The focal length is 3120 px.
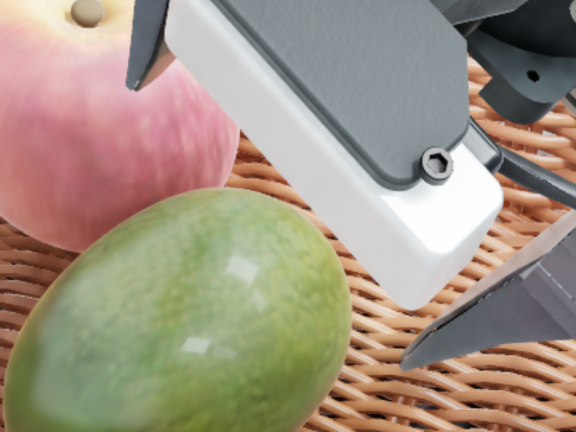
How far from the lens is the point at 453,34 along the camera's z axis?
19.03 inches

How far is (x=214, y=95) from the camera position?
50.3cm

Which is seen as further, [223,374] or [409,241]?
[223,374]

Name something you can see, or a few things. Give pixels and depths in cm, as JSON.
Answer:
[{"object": "green fruit", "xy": [204, 272], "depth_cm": 65.4}]

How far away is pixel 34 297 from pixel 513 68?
0.707 feet

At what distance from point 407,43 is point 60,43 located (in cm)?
21.1

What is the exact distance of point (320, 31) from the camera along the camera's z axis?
48.0 cm

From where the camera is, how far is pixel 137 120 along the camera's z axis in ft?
2.229

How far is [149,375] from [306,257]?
49 millimetres

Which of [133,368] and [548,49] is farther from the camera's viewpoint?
[133,368]

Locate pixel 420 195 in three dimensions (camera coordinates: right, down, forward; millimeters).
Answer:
(20, -3, 479)

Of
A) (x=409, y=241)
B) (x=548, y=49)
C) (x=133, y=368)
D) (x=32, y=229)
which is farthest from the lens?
(x=32, y=229)

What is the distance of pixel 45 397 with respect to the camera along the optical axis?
0.647 meters

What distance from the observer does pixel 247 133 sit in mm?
502

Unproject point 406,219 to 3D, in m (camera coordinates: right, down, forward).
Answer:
(0.018, 0.001, 0.477)

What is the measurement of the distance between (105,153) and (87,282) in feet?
0.117

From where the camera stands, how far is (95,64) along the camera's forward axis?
26.70 inches

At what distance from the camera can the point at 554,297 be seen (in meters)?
0.551
